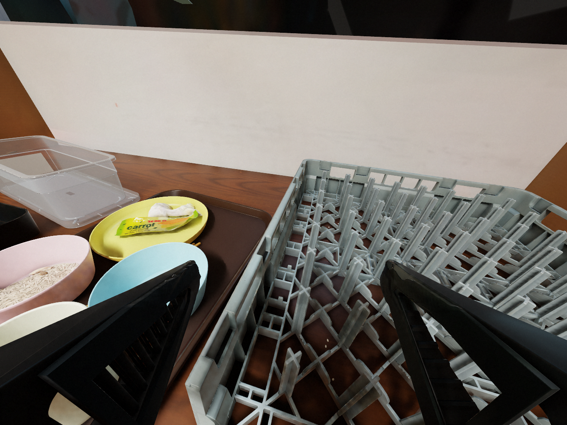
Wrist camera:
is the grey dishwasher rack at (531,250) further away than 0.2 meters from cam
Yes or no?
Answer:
Yes.
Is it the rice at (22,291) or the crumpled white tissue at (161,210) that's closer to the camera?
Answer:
The rice.
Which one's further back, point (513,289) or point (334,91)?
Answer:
Point (334,91).
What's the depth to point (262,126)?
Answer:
Around 0.552 meters.
